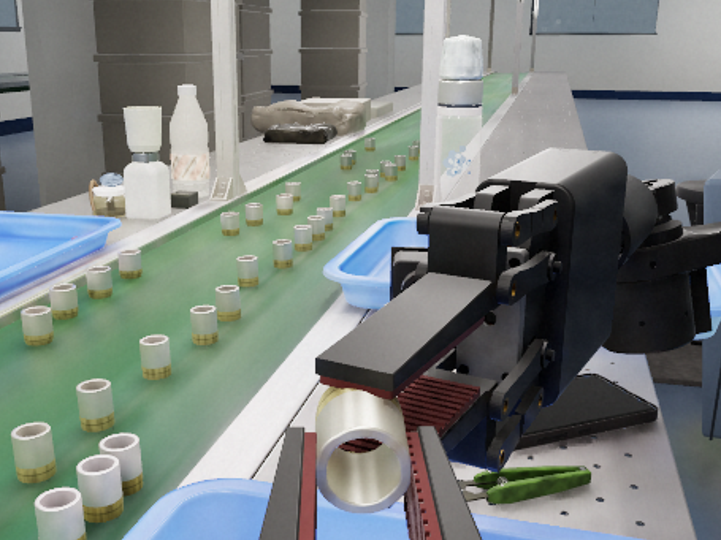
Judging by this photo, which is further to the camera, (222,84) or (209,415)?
(222,84)

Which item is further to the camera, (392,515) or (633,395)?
(633,395)

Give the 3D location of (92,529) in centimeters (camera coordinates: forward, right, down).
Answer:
(45.0, -14.8, 14.3)

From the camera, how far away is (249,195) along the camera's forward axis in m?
1.433

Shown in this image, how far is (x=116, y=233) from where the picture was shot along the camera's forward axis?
111.9 centimetres

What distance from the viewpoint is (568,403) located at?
1.902ft

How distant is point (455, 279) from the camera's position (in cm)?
27.0

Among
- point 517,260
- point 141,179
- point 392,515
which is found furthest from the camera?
point 141,179

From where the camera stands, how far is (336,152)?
201.0cm

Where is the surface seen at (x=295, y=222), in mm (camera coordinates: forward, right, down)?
(1248, -99, -72)

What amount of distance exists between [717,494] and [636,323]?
1.560m

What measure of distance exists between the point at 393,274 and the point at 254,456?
0.227m

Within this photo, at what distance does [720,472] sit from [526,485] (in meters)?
1.710

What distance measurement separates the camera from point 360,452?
0.228 meters

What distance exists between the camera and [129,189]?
1.191 meters

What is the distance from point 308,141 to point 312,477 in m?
1.934

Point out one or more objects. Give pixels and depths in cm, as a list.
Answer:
- blue tray (5, 254): 99.5 cm
- sleeve (390, 482): 20.1 cm

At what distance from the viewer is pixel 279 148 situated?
79.53 inches
